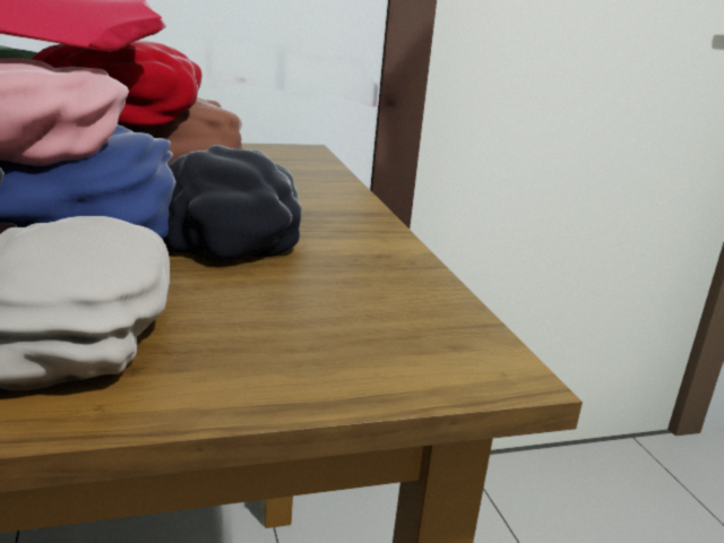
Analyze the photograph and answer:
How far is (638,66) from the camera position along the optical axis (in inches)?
55.87

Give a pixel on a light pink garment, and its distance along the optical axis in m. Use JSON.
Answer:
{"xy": [34, 123], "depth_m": 0.615}

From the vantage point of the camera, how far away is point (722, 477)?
169.3cm

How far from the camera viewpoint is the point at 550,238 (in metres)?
1.522

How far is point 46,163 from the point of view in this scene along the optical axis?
648 millimetres

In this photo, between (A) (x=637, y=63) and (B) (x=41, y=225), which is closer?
(B) (x=41, y=225)

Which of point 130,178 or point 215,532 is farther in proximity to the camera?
point 215,532

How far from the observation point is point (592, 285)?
5.268ft

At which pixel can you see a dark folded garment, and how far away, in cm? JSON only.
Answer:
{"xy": [215, 223], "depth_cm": 69.2}

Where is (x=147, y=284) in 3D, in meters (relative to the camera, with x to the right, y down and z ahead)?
(-0.159, 0.010, 0.530)

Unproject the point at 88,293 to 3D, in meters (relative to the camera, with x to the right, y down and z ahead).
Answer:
(-0.186, 0.015, 0.484)

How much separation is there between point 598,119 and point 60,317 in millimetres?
1235

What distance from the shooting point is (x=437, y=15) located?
1.265 meters

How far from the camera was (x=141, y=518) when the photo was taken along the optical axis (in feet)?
4.620

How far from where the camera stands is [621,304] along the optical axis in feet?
5.422

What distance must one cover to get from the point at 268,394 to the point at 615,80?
1177mm

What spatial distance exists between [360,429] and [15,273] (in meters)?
0.262

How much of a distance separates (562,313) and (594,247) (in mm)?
167

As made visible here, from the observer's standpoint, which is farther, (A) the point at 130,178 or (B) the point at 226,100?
(B) the point at 226,100
